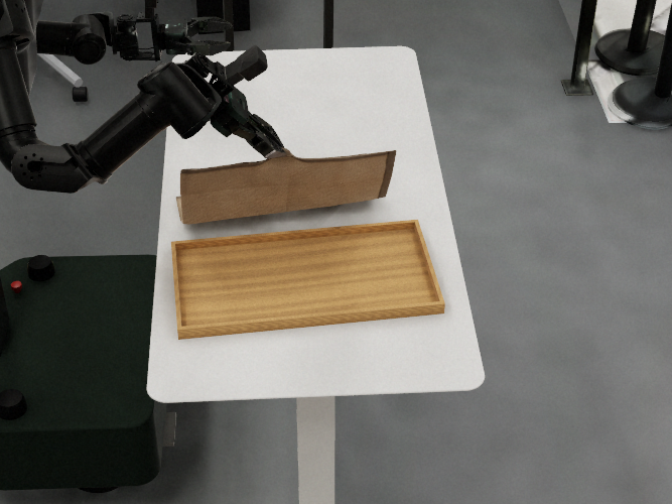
Please tell me the depth of the wooden tray at column 195, row 332 as seen from the camera. Measure in metres. Number only. -> 2.3
Quick one: depth of the tan towel at column 278, row 185, in metres? Number only. -> 2.5
How far is the tan towel at column 278, row 185 away from pixel column 14, row 274, in metres? Number only. -> 1.0
For this image, determine the depth of pixel column 270, row 450. Measure in metres. Number only. -> 3.2
Which one's further back, pixel column 14, row 274 or pixel column 2, row 256? -> pixel column 2, row 256
How far would I have to move to get from pixel column 246, row 395 to the wooden tray at column 195, row 332 in a straight line, in metres? Number only. -> 0.2
